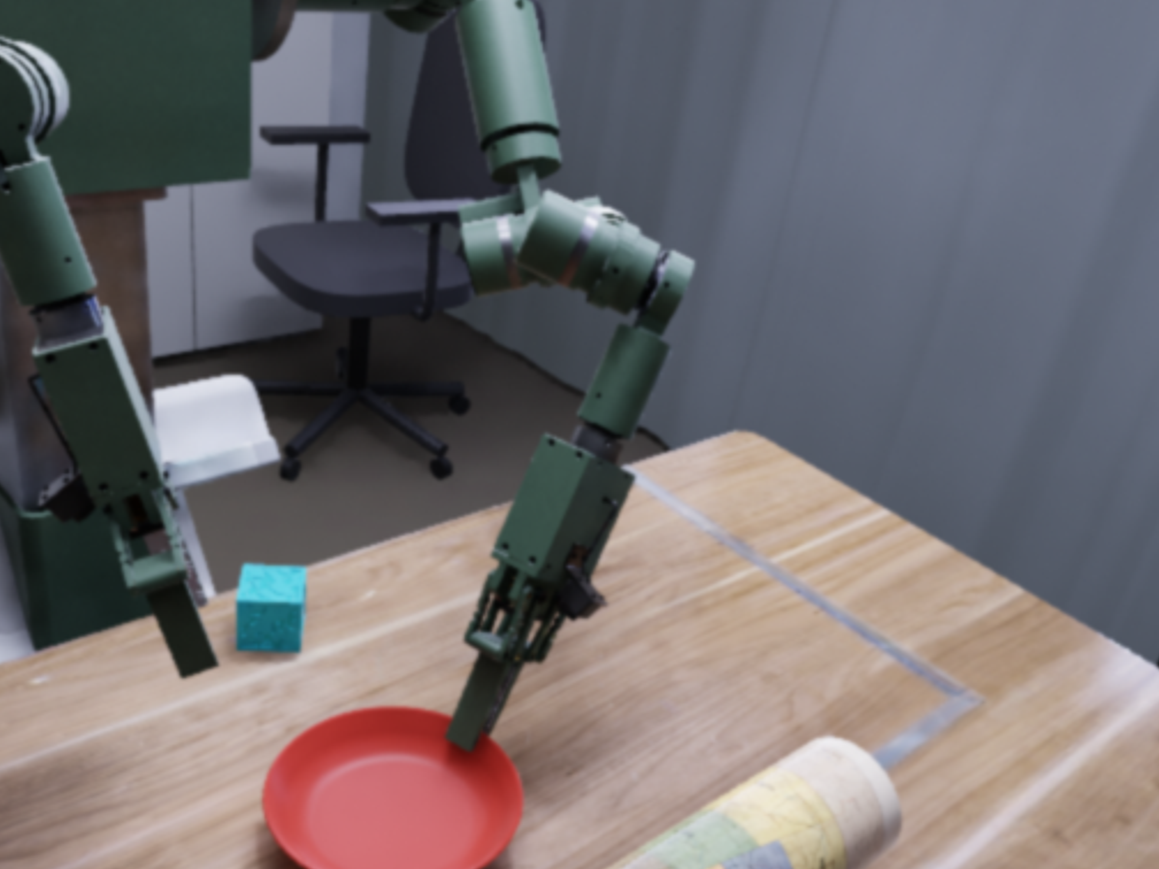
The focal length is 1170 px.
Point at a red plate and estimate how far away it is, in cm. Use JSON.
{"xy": [398, 782], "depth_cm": 83.1}
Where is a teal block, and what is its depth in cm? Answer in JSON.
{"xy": [265, 608], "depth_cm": 93.0}
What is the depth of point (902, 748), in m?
0.974
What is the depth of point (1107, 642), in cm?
116.3
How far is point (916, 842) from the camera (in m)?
0.883
